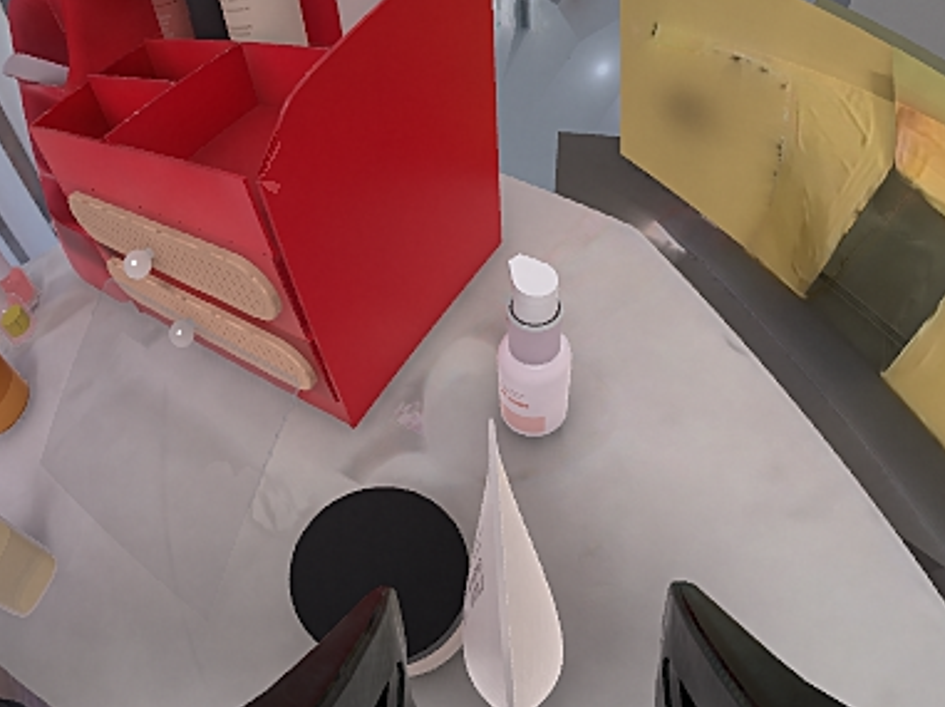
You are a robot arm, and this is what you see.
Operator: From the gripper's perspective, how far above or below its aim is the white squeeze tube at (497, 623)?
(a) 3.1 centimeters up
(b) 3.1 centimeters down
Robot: b
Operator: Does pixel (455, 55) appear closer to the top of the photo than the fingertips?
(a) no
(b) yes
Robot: b
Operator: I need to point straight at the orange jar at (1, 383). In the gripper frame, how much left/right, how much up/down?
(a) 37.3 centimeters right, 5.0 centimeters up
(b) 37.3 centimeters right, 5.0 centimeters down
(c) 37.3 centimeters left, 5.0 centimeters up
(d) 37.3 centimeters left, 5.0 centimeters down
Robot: d
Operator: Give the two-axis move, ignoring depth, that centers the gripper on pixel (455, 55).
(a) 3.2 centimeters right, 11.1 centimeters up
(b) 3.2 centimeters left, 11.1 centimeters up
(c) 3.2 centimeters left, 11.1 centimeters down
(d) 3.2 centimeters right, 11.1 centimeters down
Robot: b
